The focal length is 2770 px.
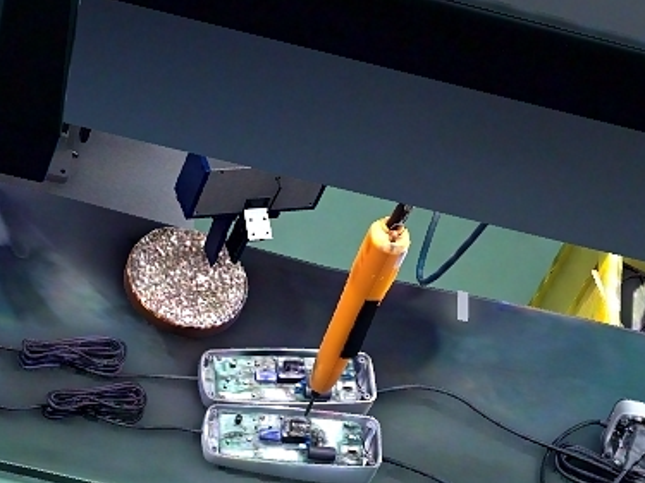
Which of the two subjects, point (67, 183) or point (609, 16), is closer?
point (609, 16)

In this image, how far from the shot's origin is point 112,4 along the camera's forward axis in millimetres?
1520

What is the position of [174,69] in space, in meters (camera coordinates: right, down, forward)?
(-0.083, -0.097, 1.558)

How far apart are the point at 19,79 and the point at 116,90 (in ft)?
0.774

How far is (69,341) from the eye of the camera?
2951mm

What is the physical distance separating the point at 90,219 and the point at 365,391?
14.41 inches

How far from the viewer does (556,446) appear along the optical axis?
3101 mm

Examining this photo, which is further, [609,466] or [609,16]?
[609,466]

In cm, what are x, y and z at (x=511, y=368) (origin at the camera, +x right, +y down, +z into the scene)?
(21.6, 14.5, 315.1)

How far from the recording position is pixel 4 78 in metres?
1.337

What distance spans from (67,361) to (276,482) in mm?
257

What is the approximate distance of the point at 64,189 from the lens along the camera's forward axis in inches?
143.41

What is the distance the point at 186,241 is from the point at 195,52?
1.541m

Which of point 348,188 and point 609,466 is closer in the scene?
point 348,188

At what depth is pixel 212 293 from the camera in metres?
3.058

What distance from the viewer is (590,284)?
3.856 meters

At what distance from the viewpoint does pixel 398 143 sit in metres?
1.597
